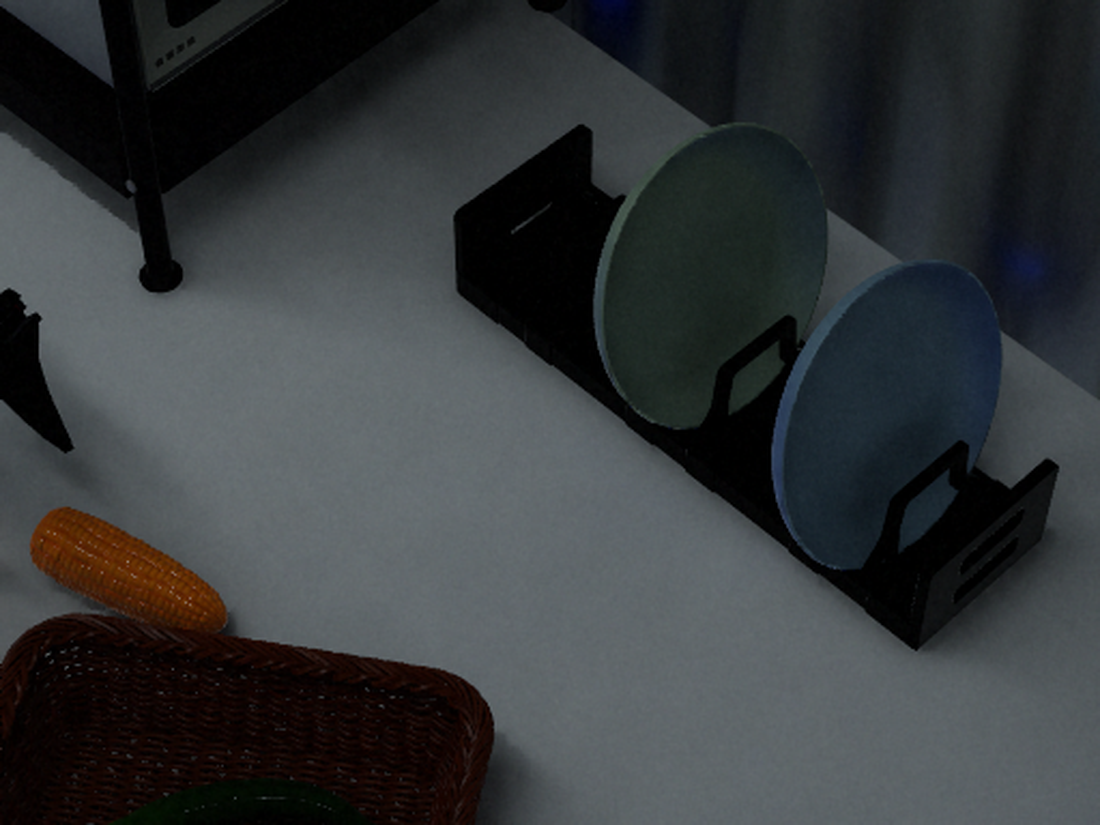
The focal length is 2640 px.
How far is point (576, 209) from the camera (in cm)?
183.2
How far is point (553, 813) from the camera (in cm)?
154.2
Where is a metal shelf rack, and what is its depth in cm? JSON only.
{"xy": [319, 46], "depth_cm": 178.8}
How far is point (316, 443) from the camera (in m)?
1.715
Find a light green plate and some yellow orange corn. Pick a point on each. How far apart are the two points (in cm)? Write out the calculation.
Light green plate: pixel (742, 250), depth ≈ 169.6 cm
Yellow orange corn: pixel (145, 581), depth ≈ 159.4 cm
Offset across the image ≈ 42.2 cm
Depth offset = 169.6 - 159.4 = 10.2 cm
Total distance = √(offset across the image² + depth offset²) = √(42.2² + 10.2²) = 43.4 cm
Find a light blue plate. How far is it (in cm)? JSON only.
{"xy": [875, 404], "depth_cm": 161.6}
